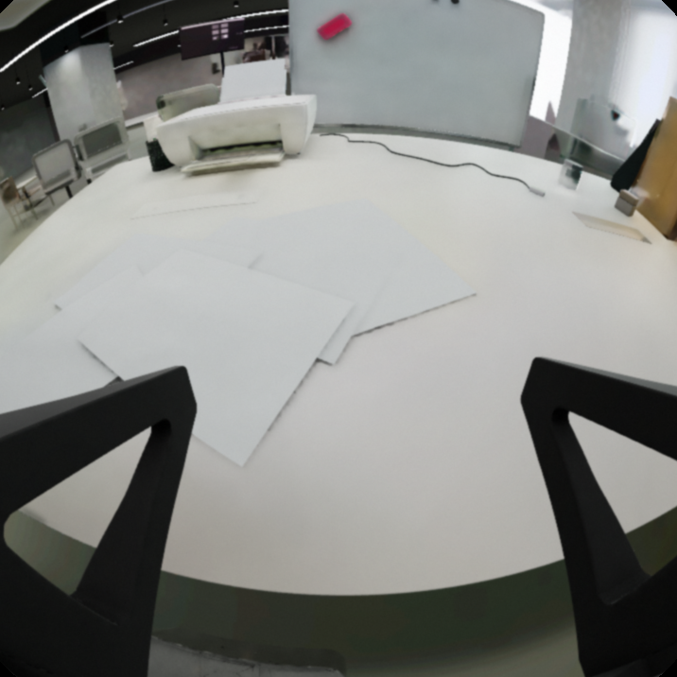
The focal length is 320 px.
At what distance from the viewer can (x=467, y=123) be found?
37.81 inches

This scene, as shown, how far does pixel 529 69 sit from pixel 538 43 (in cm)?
12.3

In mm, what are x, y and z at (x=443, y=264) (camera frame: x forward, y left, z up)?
(415, -144, 101)

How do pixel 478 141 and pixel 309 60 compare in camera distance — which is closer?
pixel 309 60

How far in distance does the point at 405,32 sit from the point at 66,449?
1.267 metres

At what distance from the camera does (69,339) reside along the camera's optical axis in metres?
0.325

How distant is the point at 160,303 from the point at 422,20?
3.860 ft

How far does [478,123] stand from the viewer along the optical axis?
955 millimetres

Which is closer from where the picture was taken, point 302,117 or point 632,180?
point 302,117

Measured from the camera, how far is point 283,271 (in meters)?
0.401

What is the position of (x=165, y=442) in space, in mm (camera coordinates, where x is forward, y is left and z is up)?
(64, 39, -24)

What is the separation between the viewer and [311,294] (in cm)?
36.8

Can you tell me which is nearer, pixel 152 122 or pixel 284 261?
pixel 284 261

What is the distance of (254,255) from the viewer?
426 millimetres

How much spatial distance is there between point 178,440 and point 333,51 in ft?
3.966

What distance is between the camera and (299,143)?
72.2 cm

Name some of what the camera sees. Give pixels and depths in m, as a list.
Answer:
- white printing paper (359, 218): 0.499 m
- white printer (205, 144): 0.740 m
- paper sheet (256, 340): 0.322 m

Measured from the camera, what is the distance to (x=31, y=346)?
317mm
